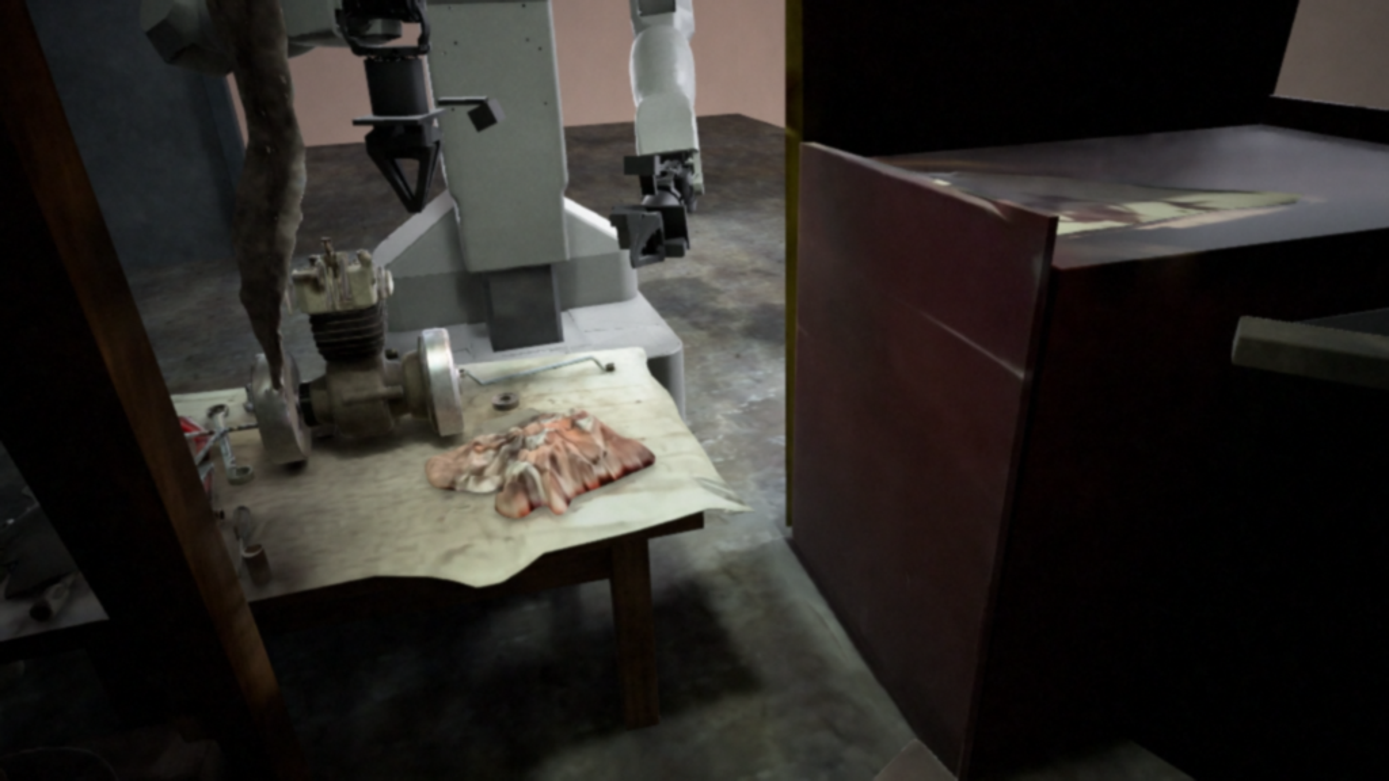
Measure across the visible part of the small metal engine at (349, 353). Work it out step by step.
Real size ~ 22.7 cm
Endpoints: (330, 237), (364, 436)
Apparent size = sqrt((364 - 330)**2 + (436 - 237)**2) = 202 px
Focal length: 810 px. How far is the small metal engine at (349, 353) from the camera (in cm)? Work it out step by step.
Distance from the camera = focal length * real size / apparent size = 810 * 22.7 / 202 = 91.0 cm
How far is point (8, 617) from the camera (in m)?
0.712
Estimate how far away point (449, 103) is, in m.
0.833
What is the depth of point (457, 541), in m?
0.794
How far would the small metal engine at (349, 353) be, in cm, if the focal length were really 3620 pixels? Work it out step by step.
Distance from the camera = focal length * real size / apparent size = 3620 * 22.7 / 202 = 406.8 cm
